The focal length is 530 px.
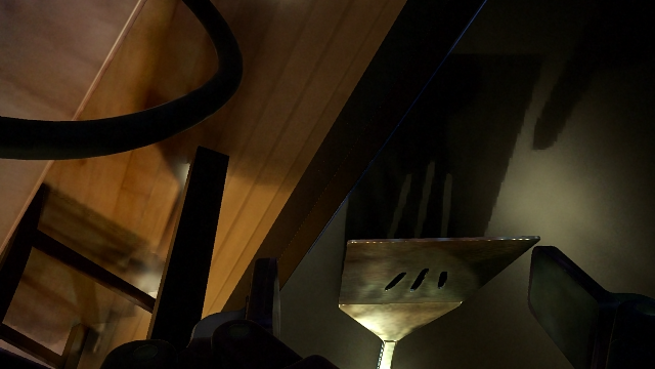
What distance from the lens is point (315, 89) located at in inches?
41.21

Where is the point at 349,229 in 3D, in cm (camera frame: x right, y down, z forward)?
(0.8, 1.7, 20.4)

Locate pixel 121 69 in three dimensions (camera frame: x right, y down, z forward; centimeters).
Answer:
(-38.9, -21.7, 100.7)

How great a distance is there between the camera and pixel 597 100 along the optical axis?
0.166m

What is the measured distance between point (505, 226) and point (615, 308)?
80 millimetres

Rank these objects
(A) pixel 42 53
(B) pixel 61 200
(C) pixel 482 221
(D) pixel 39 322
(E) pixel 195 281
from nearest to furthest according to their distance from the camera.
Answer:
(A) pixel 42 53 → (C) pixel 482 221 → (E) pixel 195 281 → (B) pixel 61 200 → (D) pixel 39 322

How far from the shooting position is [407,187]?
0.189 meters

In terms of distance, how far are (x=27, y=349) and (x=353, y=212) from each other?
59.72 inches

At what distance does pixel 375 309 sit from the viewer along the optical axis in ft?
0.773

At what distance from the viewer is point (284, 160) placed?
46.03 inches

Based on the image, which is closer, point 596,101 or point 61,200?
point 596,101

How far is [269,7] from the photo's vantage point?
3.052ft

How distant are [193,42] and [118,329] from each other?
1023 millimetres

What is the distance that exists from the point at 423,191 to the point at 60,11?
0.128 meters

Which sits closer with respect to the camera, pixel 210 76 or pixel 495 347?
pixel 495 347

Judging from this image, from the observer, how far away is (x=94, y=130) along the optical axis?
0.097 m

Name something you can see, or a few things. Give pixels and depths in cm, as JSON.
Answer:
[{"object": "metal spatula", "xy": [366, 290], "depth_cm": 20.4}, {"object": "black chair", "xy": [14, 252], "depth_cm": 107.4}]

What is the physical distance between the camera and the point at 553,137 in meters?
0.176
